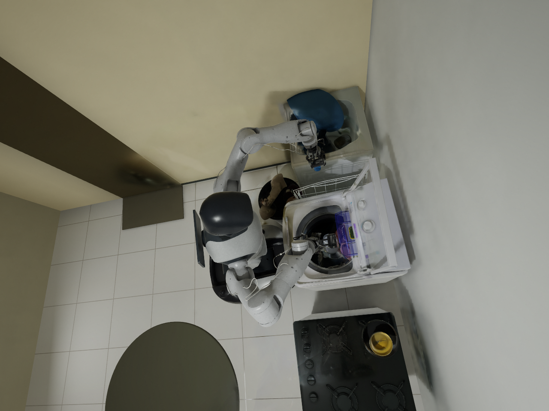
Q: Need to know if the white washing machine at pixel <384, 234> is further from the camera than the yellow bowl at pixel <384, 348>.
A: Nope
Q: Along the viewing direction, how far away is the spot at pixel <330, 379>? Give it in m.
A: 1.49 meters
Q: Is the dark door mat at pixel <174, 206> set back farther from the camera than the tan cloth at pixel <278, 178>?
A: Yep
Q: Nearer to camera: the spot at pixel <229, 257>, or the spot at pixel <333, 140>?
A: The spot at pixel <229, 257>
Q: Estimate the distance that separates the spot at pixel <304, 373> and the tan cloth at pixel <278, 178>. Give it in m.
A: 1.39 meters
